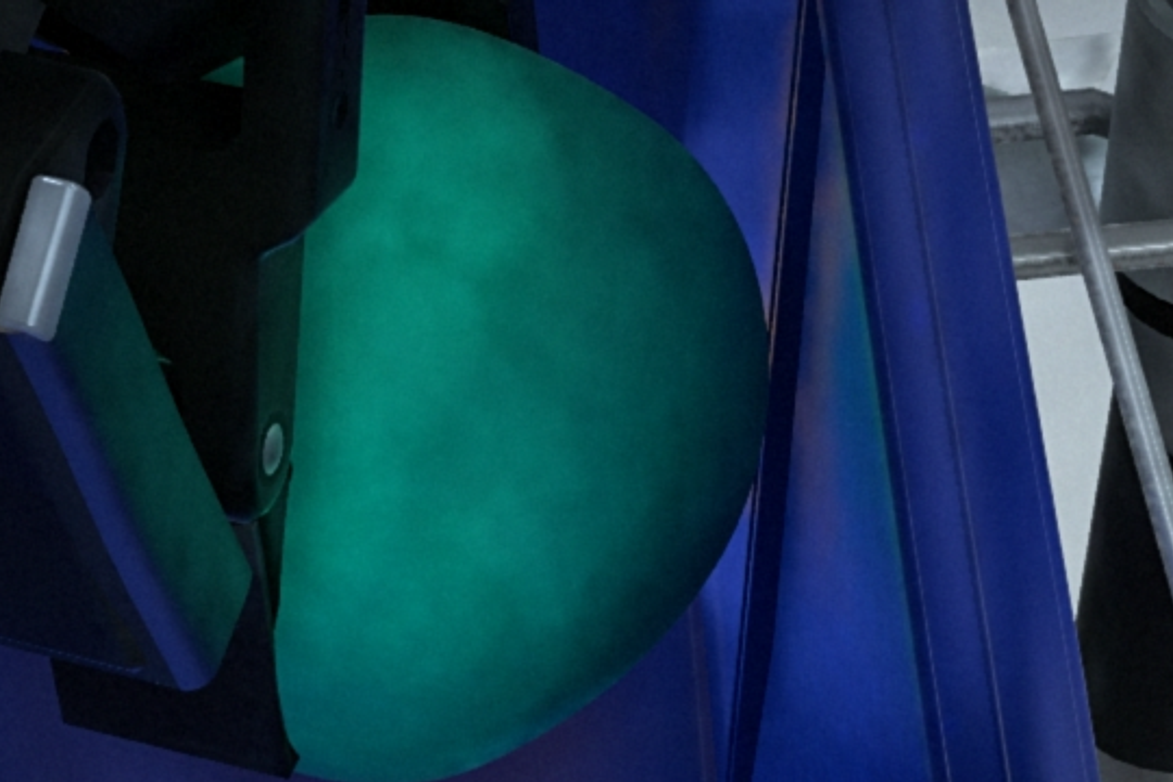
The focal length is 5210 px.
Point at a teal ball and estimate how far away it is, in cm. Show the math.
Position in the image: (607, 424)
Opposite edges: (503, 755), (556, 63)
Size in pixels = √((556 − 503)² + (755 − 63)²) = 694 px
Actual size ≈ 5.9 cm
Depth = focal length × actual size ÷ size in pixels = 5210 × 5.9 ÷ 694 = 44.3 cm
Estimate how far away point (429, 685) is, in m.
0.431
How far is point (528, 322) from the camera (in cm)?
42.4
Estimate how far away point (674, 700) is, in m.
0.536
